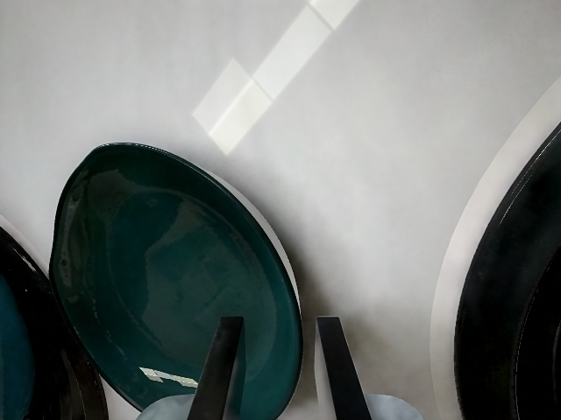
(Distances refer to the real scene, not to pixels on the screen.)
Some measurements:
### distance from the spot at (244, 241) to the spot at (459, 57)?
8.8 cm

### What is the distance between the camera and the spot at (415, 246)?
9.8 cm

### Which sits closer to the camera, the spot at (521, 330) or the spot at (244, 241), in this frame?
the spot at (521, 330)

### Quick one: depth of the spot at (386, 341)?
11.1 cm

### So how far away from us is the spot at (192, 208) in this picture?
12.2 cm

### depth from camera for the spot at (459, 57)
8.1 cm

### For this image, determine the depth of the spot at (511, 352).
8.9 cm

